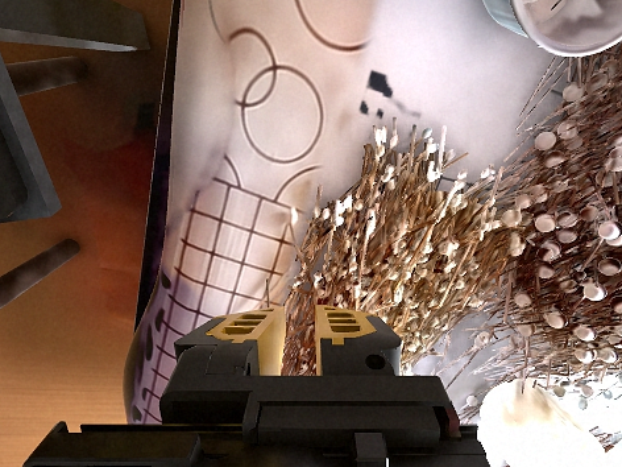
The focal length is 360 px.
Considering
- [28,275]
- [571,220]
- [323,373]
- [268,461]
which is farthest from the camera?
[28,275]

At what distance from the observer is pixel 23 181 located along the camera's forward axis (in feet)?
0.54

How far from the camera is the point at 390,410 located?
0.08 metres

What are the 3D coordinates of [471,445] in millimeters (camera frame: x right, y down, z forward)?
(36, 47, 81)

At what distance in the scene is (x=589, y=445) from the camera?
244 millimetres

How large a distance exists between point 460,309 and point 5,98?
0.26 meters

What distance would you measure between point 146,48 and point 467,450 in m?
0.56

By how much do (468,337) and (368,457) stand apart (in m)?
0.23

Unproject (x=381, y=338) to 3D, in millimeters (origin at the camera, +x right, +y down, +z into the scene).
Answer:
(22, 33, 113)

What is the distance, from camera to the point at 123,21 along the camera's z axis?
15.42 inches

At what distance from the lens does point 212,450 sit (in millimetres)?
81

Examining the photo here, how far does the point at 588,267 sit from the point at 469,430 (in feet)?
0.64

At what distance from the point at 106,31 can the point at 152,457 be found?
1.264ft

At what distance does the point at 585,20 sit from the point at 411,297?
0.548ft

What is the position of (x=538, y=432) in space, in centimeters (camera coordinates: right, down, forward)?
(16.3, 14.2, 25.6)

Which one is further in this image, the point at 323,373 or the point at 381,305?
the point at 381,305

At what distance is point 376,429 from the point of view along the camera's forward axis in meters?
0.08

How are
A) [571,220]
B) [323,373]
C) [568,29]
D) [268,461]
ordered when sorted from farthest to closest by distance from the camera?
[571,220] > [568,29] > [323,373] > [268,461]

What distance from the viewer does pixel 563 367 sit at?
0.854 feet

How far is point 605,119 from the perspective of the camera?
18.9cm

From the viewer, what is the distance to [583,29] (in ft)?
0.54

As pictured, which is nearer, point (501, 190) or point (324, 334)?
point (324, 334)

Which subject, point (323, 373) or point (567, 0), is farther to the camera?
point (567, 0)
